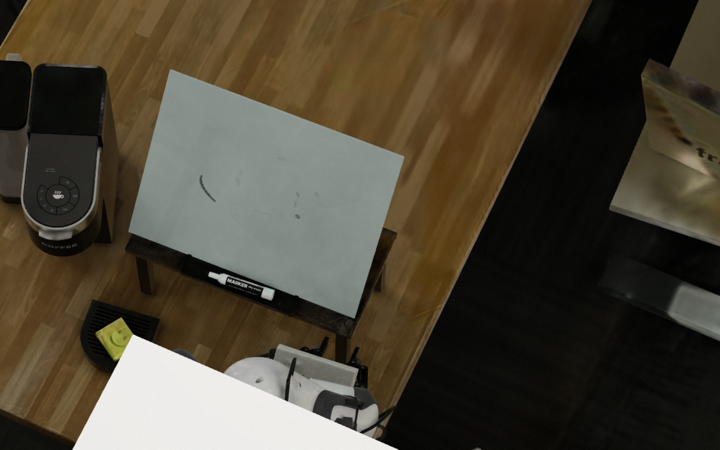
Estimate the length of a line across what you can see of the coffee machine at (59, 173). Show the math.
True span ≈ 31.4 cm
Edges: (52, 255), (69, 64)
Apparent span = √((69 - 52)² + (255 - 64)²) = 192 px
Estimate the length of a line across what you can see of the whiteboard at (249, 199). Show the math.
True span ≈ 39.7 cm
Edges: (146, 161), (376, 247)
Apparent span = √((376 - 146)² + (247 - 161)²) = 246 px
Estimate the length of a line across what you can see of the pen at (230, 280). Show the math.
True span ≈ 9.8 cm
Edges: (205, 273), (262, 291)
Apparent span = √((262 - 205)² + (291 - 273)²) = 60 px
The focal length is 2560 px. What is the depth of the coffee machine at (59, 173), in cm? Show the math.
Depth = focal length × true span / apparent span = 2560 × 31.4 / 192 = 418.7 cm
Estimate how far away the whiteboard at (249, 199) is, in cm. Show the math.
Depth = focal length × true span / apparent span = 2560 × 39.7 / 246 = 413.1 cm
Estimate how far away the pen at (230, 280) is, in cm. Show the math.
Depth = focal length × true span / apparent span = 2560 × 9.8 / 60 = 418.1 cm
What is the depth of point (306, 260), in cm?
409.5
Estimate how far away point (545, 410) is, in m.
5.055
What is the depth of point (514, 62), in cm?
453.6
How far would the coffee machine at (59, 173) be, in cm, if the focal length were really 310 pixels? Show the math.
Depth = focal length × true span / apparent span = 310 × 31.4 / 192 = 50.7 cm
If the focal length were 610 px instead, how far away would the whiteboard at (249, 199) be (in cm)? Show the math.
Depth = focal length × true span / apparent span = 610 × 39.7 / 246 = 98.4 cm
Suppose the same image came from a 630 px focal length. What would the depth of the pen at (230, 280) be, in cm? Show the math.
Depth = focal length × true span / apparent span = 630 × 9.8 / 60 = 102.9 cm
